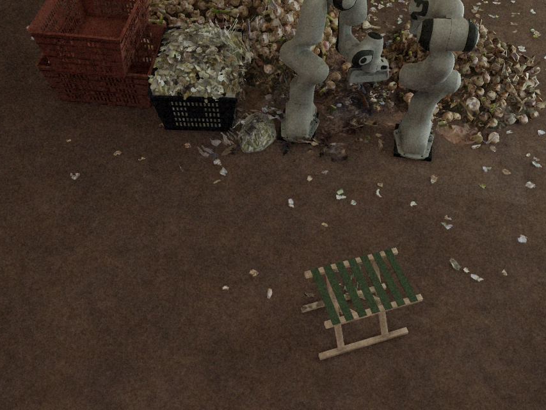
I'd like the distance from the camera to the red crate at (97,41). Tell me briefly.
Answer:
Roughly 7.7 ft.
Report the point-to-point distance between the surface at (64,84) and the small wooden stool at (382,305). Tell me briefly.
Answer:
Straight line: 5.9 ft.
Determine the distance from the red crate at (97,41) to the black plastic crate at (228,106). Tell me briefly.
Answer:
Around 1.9 ft, point to point.
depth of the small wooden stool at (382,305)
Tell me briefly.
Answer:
Somewhere near 5.8 ft.
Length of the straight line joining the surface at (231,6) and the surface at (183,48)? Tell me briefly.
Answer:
About 2.0 ft, straight-line.
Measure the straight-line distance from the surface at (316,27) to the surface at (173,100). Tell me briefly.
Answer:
Straight line: 2.3 ft.
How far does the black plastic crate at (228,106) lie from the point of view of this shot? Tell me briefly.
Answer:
8.1 ft, roughly.
